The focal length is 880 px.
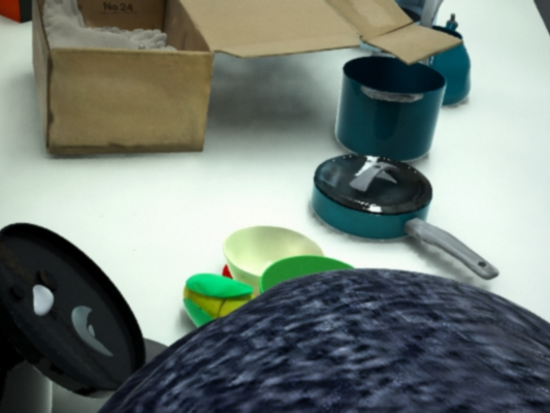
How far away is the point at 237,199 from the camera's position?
0.843 meters

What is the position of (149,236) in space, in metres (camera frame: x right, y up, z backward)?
(-0.110, -0.027, -0.771)

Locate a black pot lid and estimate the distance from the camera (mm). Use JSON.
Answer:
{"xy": [67, 326], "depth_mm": 531}

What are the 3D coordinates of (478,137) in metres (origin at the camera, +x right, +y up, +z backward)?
(0.238, 0.080, -1.023)

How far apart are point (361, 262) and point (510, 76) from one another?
560 mm

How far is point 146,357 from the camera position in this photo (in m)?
0.552

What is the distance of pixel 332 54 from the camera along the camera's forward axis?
1.222m

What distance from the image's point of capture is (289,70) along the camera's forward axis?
115.1cm

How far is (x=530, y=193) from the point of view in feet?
2.992

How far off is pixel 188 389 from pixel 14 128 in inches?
23.96

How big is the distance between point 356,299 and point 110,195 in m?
0.439

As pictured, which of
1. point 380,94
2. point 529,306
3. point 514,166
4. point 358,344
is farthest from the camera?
point 514,166

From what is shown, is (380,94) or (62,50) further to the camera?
(380,94)

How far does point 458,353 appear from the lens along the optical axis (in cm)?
40.0

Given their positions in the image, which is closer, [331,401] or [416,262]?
[331,401]

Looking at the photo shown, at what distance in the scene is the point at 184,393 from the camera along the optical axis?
39.1 cm

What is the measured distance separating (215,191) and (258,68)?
340 mm

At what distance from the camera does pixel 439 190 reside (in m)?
0.899
